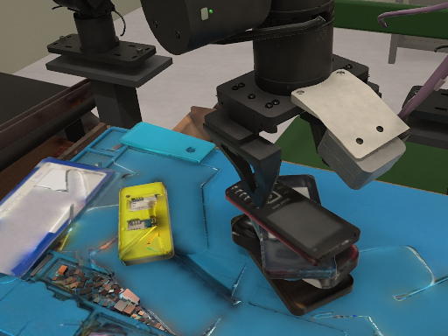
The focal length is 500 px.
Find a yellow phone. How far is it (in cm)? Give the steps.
Location: (148, 225)
Opposite edges: (118, 227), (170, 220)
Span in pixels = √((170 - 118)² + (227 - 220)²) = 52 px
True span ≈ 5.6 cm
Distance from the camera = focal length · true span / span in pixels = 500 · 5.6 / 52 = 53.8 cm
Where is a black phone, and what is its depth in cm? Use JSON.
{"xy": [295, 294], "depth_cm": 43.8}
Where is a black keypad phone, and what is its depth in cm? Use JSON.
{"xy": [313, 234], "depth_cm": 42.9}
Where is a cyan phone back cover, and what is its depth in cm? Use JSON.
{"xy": [177, 144], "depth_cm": 66.7}
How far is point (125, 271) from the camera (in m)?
0.496
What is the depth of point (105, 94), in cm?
91.2
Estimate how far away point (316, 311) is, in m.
0.440
